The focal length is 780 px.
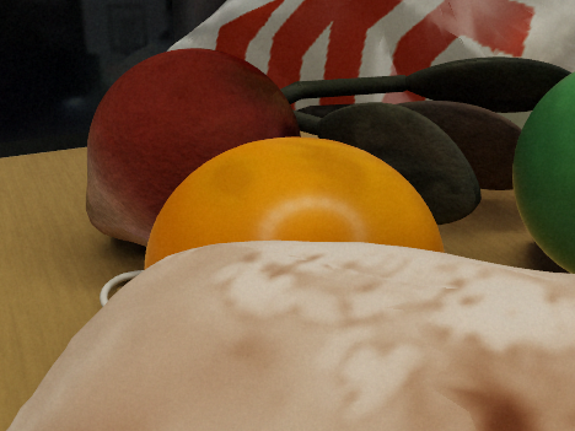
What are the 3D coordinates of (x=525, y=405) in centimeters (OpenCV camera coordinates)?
(3.3, 2.7, 11.0)

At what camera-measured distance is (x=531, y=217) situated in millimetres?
255

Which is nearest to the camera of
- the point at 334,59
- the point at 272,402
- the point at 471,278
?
the point at 272,402

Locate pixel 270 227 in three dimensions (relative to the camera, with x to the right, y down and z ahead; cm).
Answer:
(-0.4, 0.3, 17.4)

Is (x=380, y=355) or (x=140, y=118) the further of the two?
(x=140, y=118)

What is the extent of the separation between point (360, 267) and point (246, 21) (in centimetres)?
37.5

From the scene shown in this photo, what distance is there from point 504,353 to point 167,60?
0.609ft

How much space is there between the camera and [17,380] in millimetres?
223

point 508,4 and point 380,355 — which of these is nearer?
point 380,355

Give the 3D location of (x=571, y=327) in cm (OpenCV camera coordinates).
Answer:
(4.4, 1.7, 12.1)

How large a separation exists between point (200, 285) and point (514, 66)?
8.21 inches

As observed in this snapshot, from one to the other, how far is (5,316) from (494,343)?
0.617 feet

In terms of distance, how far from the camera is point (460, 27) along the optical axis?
43.1 centimetres

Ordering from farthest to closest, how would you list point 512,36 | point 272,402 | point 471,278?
1. point 512,36
2. point 471,278
3. point 272,402

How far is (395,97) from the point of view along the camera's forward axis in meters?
0.441

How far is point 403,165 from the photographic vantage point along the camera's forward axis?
27.1cm

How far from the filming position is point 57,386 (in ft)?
0.388

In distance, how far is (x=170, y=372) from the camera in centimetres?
10.8

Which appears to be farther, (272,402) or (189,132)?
(189,132)

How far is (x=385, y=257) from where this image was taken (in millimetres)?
141

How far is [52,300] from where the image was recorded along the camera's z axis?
0.268 m

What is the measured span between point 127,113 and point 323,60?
222mm
